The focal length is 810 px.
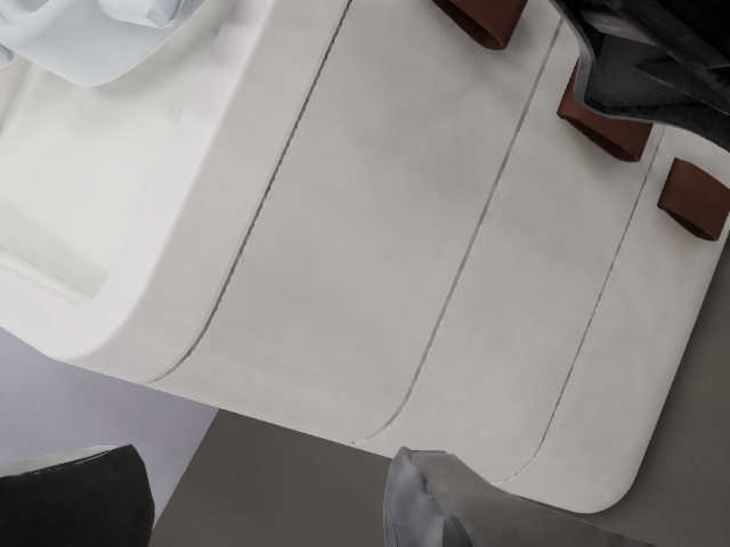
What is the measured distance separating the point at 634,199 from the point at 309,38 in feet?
0.522

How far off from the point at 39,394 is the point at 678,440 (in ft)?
1.199

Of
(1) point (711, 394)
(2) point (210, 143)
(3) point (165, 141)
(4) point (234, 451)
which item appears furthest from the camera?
(4) point (234, 451)

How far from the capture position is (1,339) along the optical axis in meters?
0.470

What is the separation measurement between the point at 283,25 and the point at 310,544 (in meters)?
0.346

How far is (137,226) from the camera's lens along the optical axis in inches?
7.59

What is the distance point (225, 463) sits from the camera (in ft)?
1.783

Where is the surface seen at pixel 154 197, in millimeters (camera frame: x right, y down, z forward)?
(-50, -18, 192)

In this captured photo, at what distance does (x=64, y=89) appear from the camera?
11.72 inches

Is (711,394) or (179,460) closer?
(711,394)

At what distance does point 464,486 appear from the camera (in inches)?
2.72

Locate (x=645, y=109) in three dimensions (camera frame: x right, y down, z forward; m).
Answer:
(0.072, -0.042, 0.208)

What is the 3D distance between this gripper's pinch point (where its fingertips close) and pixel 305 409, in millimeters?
135

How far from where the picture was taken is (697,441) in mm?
337

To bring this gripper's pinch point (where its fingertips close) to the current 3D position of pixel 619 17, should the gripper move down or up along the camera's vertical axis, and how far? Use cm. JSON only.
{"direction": "up", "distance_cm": 6.0}

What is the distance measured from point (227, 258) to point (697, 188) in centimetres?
20.5

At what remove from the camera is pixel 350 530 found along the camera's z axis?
0.448 m

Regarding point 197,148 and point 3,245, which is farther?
point 3,245

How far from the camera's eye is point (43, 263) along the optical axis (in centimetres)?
25.5

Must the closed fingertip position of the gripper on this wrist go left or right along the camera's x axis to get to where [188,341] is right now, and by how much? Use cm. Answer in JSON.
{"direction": "left", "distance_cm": 3.0}

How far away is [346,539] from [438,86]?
0.978ft

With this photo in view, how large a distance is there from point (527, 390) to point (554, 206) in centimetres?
6.5

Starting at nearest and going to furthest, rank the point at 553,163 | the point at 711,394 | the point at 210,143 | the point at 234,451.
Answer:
1. the point at 210,143
2. the point at 553,163
3. the point at 711,394
4. the point at 234,451

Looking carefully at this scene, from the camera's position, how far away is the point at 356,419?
24.2 cm

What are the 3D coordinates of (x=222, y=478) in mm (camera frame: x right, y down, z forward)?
(-95, 136, 540)

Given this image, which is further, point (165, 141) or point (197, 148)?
point (165, 141)

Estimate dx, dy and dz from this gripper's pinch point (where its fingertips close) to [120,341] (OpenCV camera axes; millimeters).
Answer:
(-44, -3, 92)
